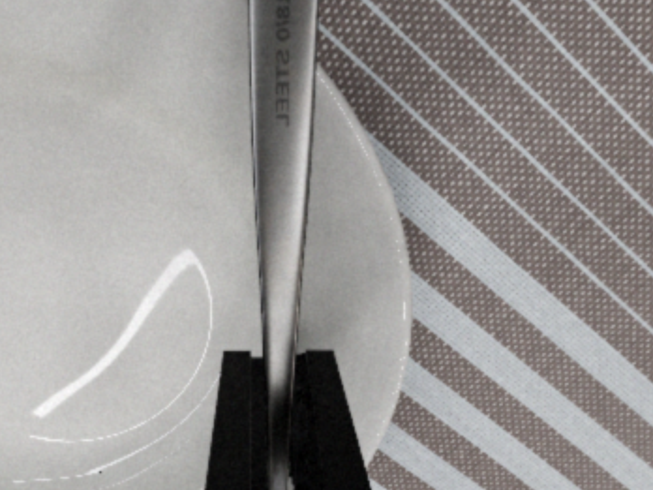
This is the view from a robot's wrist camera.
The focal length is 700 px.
depth to pixel (64, 38) = 6.2 inches
far object pixel (318, 385) vs pixel (385, 340) = pixel (385, 340)
estimated depth of pixel (443, 342) = 9.1 inches
camera depth of pixel (89, 134) = 7.2 inches
depth reading for pixel (12, 74) = 6.6 inches
